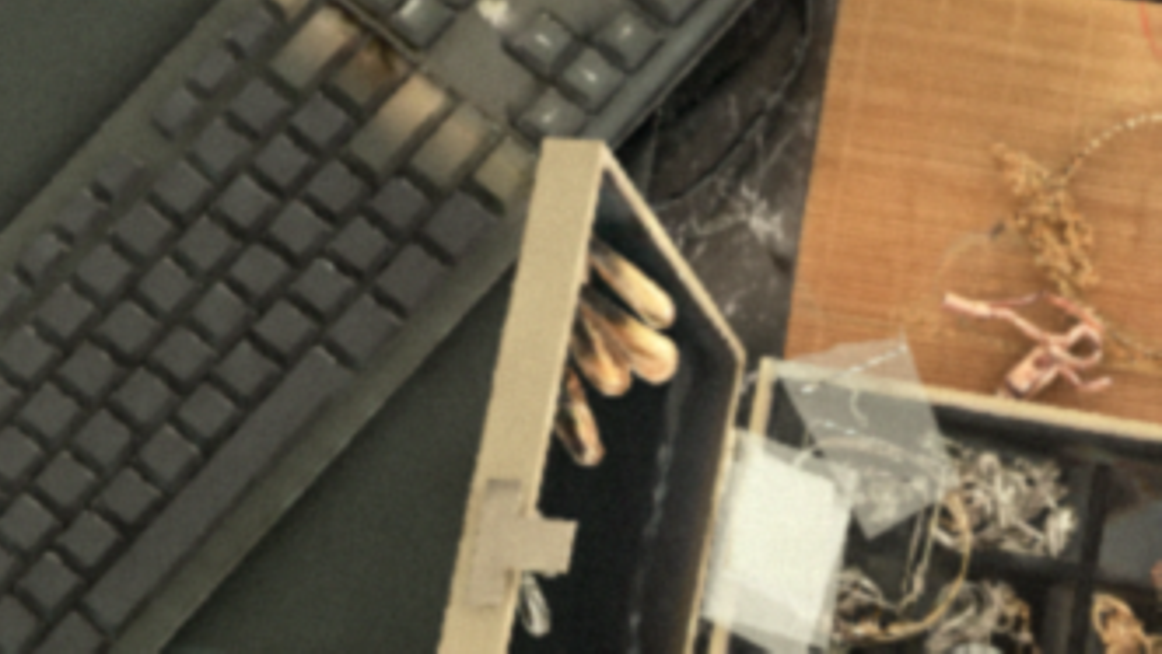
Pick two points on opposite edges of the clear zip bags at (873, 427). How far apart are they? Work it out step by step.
Actual size ≈ 3.7 cm
Opposite edges: (823, 453), (927, 401)
Size in pixels = sqrt((927 - 823)^2 + (453 - 401)^2) = 116 px
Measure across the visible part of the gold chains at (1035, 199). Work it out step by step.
Actual size ≈ 5.9 cm
Opposite edges: (997, 142), (1094, 286)
Size in pixels = sqrt((1094 - 997)^2 + (286 - 142)^2) = 174 px
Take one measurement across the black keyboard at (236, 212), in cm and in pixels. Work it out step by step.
Actual size ≈ 13.1 cm
Opposite edges: (122, 106), (409, 372)
Size in pixels = sqrt((409 - 122)^2 + (372 - 106)^2) = 391 px
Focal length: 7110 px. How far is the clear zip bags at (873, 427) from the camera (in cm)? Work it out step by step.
Depth = focal length * actual size / size in pixels = 7110 * 3.7 / 116 = 226.8 cm
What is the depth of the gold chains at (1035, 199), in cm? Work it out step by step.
Depth = focal length * actual size / size in pixels = 7110 * 5.9 / 174 = 241.1 cm
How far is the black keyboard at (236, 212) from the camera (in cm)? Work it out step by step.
Depth = focal length * actual size / size in pixels = 7110 * 13.1 / 391 = 238.2 cm
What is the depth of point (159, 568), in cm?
228.0
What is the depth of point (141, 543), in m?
2.283
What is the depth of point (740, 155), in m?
2.377
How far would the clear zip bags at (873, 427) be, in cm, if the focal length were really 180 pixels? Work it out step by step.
Depth = focal length * actual size / size in pixels = 180 * 3.7 / 116 = 5.7 cm
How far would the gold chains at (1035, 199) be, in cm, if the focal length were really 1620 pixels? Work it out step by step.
Depth = focal length * actual size / size in pixels = 1620 * 5.9 / 174 = 54.9 cm
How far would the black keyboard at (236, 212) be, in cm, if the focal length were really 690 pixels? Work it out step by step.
Depth = focal length * actual size / size in pixels = 690 * 13.1 / 391 = 23.1 cm
